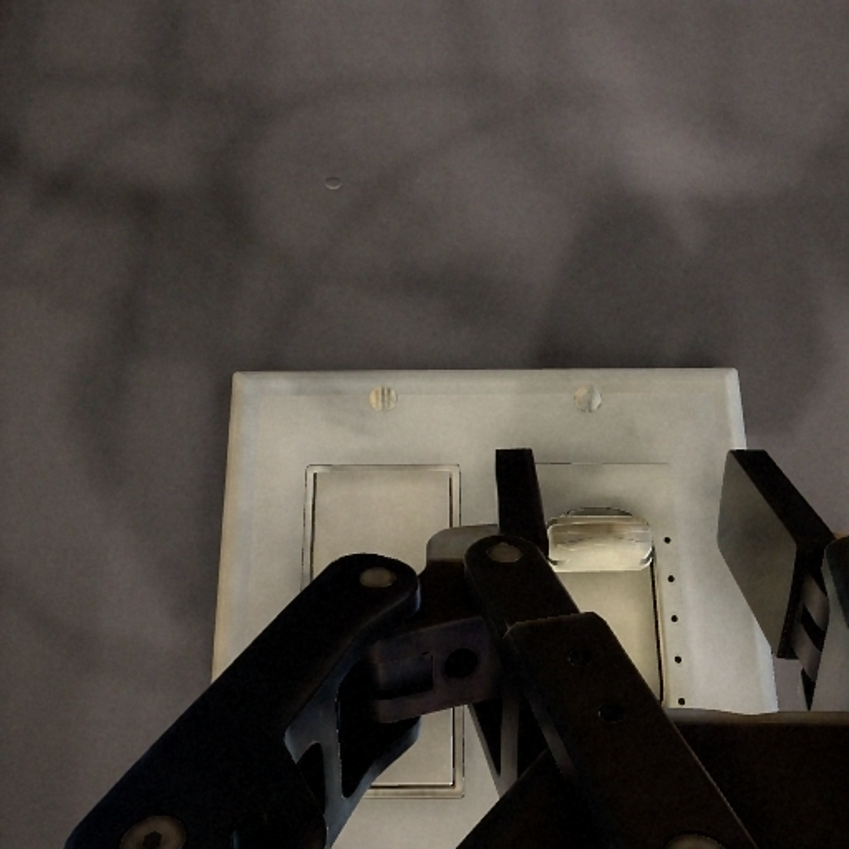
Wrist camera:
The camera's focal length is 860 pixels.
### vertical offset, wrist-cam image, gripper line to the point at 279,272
33 mm up.

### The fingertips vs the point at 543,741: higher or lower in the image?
Higher.

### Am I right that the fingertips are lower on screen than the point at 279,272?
Yes.

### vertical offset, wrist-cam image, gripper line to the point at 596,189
51 mm up.

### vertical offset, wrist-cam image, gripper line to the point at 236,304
26 mm up.

